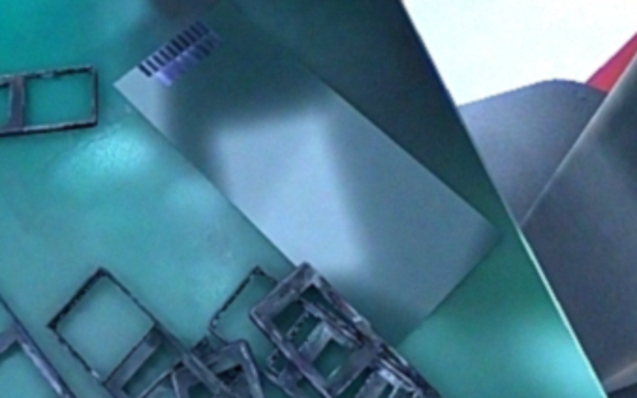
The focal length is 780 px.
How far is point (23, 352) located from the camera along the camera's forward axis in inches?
19.58

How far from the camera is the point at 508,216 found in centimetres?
54.8

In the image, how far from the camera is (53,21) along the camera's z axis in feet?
1.97

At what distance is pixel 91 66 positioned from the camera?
0.57 m

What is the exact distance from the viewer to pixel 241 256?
52.9 centimetres

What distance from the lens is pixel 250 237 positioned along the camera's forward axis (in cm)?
53.4

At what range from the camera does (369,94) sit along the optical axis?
582mm

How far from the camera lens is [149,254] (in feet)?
1.73
